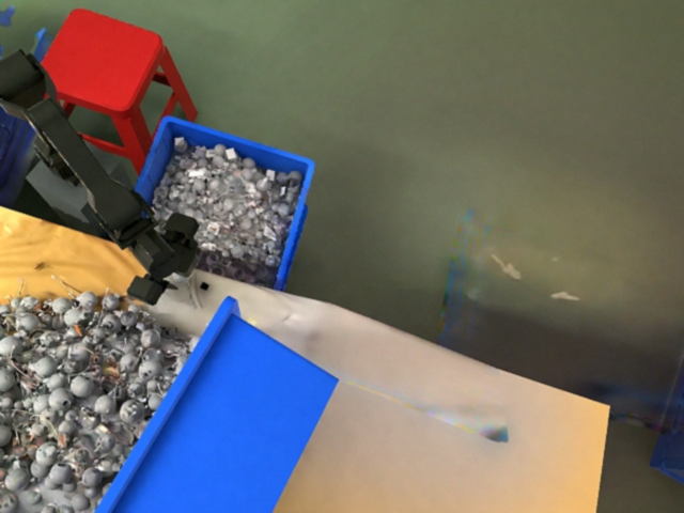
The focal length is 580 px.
Would the blue crate at (x=229, y=382) be farther from the viewpoint than the blue bin at (x=274, y=155)? Write 1 for yes and 0 for no. -> 0
Of pixel (x=160, y=416) and the red stool at (x=124, y=55), which has the smaller depth? -> pixel (x=160, y=416)
Checking: how far is the blue bin at (x=274, y=155) from the red stool at (x=124, y=55)? Use mm. -> 561
Find the distance between pixel (x=247, y=438) and the camera. Use mm. -> 771
